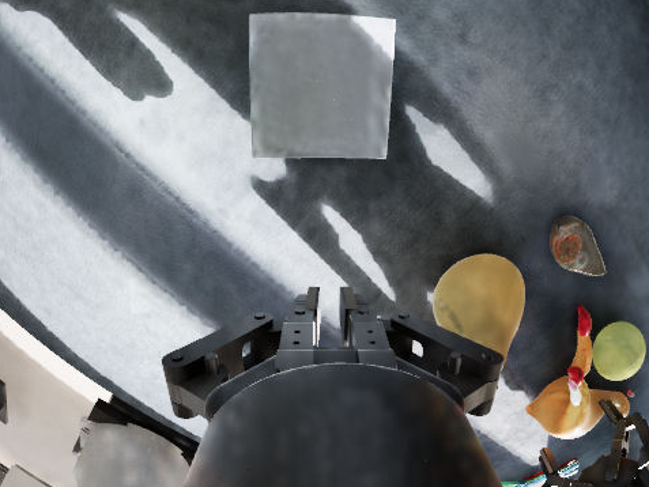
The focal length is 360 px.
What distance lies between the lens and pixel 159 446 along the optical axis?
0.354 metres

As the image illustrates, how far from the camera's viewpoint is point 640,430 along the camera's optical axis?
23.0 cm

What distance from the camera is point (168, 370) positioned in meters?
0.114

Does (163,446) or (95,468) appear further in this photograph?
(163,446)

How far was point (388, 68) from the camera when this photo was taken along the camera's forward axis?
0.492 feet

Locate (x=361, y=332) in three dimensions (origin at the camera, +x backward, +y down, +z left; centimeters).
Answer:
(-13.4, 3.4, -1.4)

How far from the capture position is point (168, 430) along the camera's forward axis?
37.8 cm

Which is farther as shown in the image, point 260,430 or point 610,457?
point 610,457

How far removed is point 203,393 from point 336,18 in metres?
0.163

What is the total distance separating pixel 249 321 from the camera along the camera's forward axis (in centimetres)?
15.4

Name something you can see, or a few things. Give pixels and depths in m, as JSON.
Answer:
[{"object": "orange rubber chicken", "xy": [559, 415], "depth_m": 0.296}, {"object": "yellow green ball", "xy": [627, 354], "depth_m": 0.261}, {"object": "white cube", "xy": [327, 106], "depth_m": 0.158}]

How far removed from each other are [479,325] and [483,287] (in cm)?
2.8

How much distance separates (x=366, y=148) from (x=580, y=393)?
1.103 ft

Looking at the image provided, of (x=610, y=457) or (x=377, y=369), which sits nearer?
(x=377, y=369)

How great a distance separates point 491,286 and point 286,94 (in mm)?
181

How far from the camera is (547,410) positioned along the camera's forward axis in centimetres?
31.1

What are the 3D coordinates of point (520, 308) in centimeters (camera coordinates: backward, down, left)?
(-23.3, 4.7, -14.3)

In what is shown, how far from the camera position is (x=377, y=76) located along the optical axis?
0.498ft
